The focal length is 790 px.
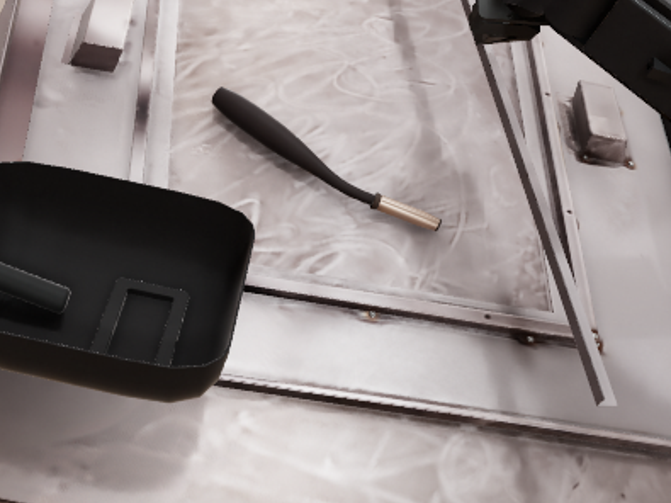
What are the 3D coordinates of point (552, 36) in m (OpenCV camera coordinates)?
(0.304, -0.304, 1.204)

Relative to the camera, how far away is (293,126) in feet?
3.19

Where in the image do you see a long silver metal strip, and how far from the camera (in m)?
(569,299), 0.720 m

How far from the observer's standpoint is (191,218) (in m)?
0.76

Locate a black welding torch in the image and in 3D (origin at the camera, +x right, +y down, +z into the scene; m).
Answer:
[301,155], at (-0.041, -0.109, 0.912)

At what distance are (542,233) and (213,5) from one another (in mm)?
562

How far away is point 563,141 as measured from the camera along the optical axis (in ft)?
3.52

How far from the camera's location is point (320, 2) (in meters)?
1.13

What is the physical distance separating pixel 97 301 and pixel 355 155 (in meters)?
0.38

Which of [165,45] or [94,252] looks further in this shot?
[165,45]

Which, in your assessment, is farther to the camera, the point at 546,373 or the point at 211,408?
the point at 546,373

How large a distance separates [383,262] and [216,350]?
252 millimetres

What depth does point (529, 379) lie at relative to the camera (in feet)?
2.75

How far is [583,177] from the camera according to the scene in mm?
1042

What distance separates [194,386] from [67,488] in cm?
15.3

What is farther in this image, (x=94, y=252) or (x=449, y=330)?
(x=449, y=330)

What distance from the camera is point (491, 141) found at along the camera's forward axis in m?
1.05

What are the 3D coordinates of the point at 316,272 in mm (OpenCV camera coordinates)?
(-21, 23, 853)

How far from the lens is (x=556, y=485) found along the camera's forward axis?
30.62 inches

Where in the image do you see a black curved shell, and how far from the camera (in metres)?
[73, 296], 0.739 metres
